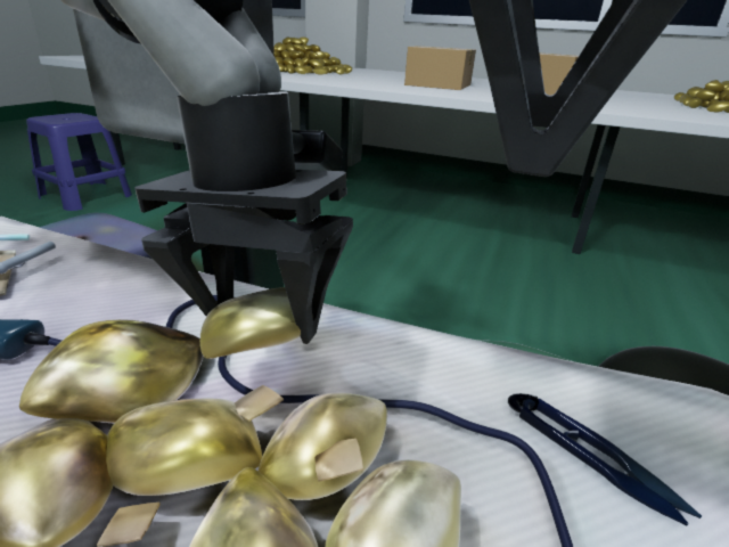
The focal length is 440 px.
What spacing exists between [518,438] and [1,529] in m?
0.27

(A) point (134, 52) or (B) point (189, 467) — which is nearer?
(B) point (189, 467)

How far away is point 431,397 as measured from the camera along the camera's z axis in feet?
1.05

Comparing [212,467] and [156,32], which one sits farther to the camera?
[212,467]

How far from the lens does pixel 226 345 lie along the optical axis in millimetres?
253

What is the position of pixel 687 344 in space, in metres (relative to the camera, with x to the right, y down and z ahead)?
(1.193, 0.263, 1.637)

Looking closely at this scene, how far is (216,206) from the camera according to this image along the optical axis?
0.738 ft

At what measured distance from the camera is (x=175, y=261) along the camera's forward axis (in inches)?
9.90

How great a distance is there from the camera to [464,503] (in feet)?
0.81

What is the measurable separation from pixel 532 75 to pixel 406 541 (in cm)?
22.1

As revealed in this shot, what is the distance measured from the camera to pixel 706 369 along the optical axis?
1.22 meters

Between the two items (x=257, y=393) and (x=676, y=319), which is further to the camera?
(x=676, y=319)

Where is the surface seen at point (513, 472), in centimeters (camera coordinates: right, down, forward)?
(9.0, 12.0, 26.7)

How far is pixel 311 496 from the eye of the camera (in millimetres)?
220

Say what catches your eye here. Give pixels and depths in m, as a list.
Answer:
- dark navy power cord [547,486]: 0.253 m
- gold ornament [227,326]: 0.257 m
- dark blue thread snips [650,492]: 0.254 m

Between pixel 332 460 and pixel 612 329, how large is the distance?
177.3 centimetres

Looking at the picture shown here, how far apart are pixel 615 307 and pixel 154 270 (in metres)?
1.88

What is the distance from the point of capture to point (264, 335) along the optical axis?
255 mm
